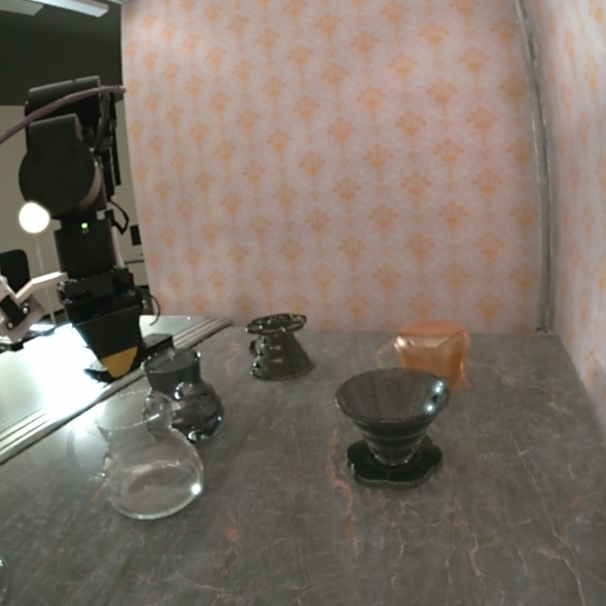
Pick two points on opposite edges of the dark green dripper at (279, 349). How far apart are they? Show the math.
Actual span: about 10.4 cm
Endpoints: (273, 314), (285, 379)
Span in the image = sqrt((285 - 273)^2 + (379 - 314)^2) = 66 px
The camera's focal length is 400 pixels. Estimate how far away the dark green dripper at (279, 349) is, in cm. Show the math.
Distance from the camera = focal length * actual span / span in the image = 400 * 10.4 / 66 = 63.0 cm
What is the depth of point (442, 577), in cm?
24.1
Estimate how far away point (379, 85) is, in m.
0.70
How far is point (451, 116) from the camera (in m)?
0.67
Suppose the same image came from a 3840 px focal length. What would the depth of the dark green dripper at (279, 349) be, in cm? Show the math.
Distance from the camera = focal length * actual span / span in the image = 3840 * 10.4 / 66 = 605.1 cm
